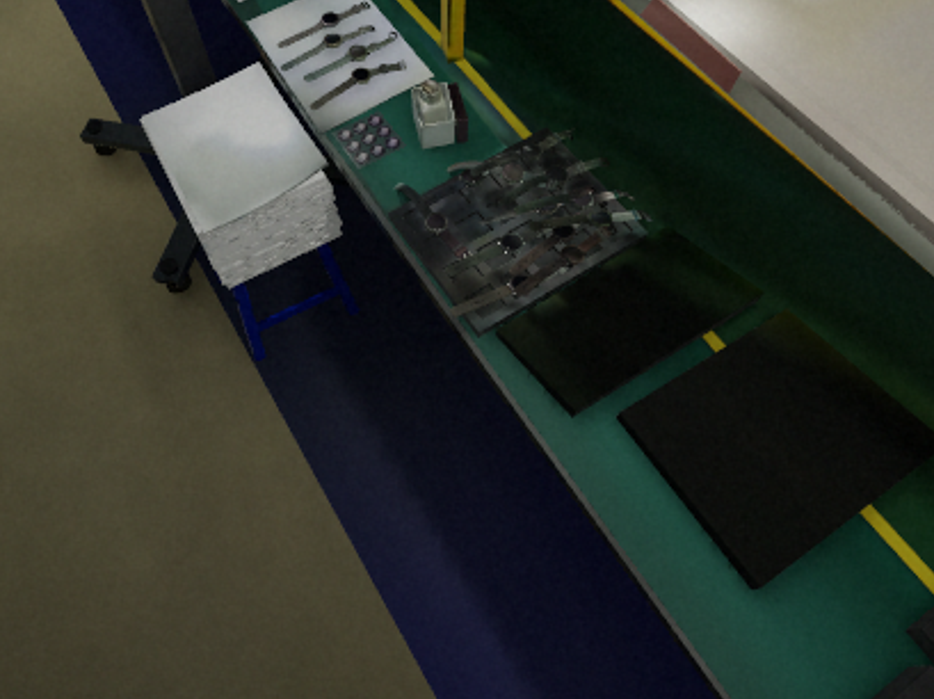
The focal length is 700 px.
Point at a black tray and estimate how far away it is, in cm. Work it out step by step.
Pixel: (631, 302)
Edges: (600, 267), (659, 361)
Apparent size = √((659 - 600)² + (361 - 267)²) = 111 px
Actual size ≈ 21.9 cm
Depth = focal length × actual size / apparent size = 700 × 21.9 / 111 = 138.1 cm
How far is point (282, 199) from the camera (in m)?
1.60
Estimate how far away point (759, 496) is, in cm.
114.7
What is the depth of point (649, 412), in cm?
122.5
